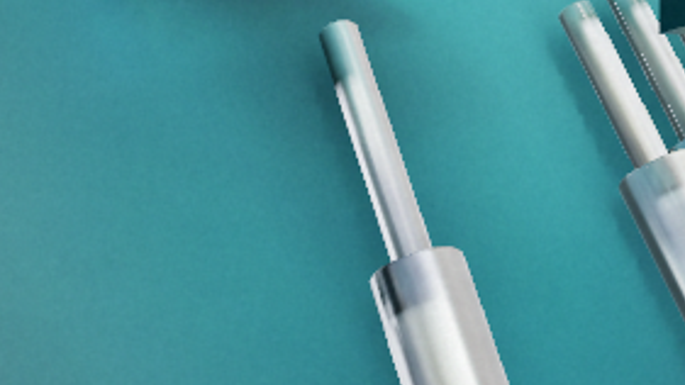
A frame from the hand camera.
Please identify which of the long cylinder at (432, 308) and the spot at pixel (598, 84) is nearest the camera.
the long cylinder at (432, 308)

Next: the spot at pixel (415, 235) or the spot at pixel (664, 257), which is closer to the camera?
the spot at pixel (415, 235)

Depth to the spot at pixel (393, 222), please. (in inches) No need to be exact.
6 inches

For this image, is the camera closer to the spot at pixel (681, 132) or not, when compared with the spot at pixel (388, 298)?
no

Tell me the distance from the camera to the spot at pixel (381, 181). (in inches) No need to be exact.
6 inches

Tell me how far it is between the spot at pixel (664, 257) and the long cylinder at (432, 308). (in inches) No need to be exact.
2 inches

